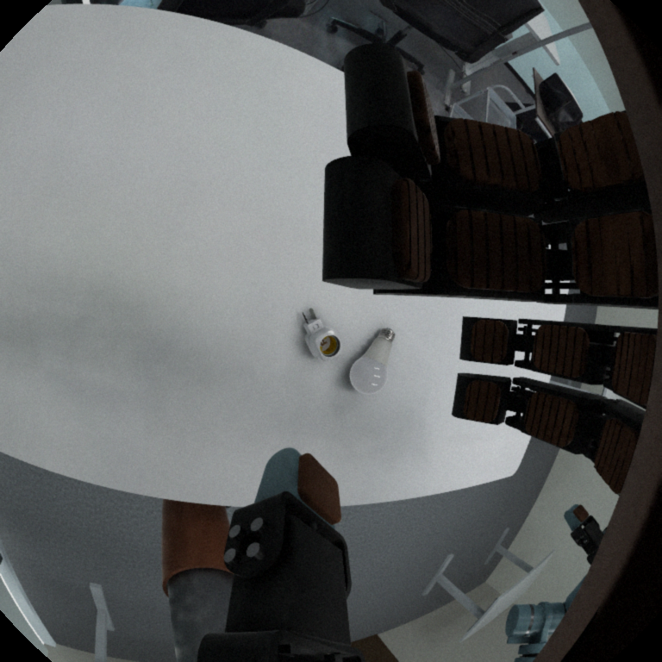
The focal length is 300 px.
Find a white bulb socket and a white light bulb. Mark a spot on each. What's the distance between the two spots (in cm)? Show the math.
White bulb socket: pixel (321, 346), depth ≈ 44.6 cm
White light bulb: pixel (371, 375), depth ≈ 44.1 cm
Difference in the image plane ≈ 8.8 cm
Depth difference = 44.6 − 44.1 = 0.5 cm
Total distance = √(difference in the image plane² + depth difference²) = √(8.8² + 0.5²) = 8.8 cm
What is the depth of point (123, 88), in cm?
26.1
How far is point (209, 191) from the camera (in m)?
0.356
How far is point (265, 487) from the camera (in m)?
0.077
